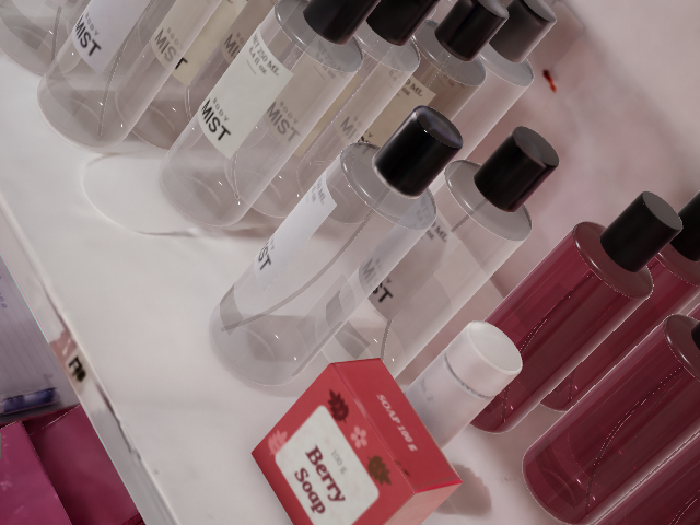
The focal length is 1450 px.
<question>Depth reading at the red carton located at [346, 412]? Answer in a sentence.</question>
<answer>Along the camera's viewing axis, the red carton located at [346, 412] is 0.641 meters out.</answer>
<question>Let me know the depth of the clear bottle located at [85, 95]. Answer in a sentence.</question>
<answer>The distance between the lens and the clear bottle located at [85, 95] is 0.748 meters.</answer>
<question>What's the distance from my viewpoint to the dark pink bottle located at [576, 447]? Answer in a sentence.</question>
<answer>From where the picture was taken, the dark pink bottle located at [576, 447] is about 0.771 meters away.</answer>
<question>Given pixel [276, 238] and pixel [73, 512], return the one closer to the camera. Answer in a sentence.</question>
<answer>In the depth comparison of pixel [276, 238] and pixel [73, 512], the closer one is pixel [276, 238].</answer>
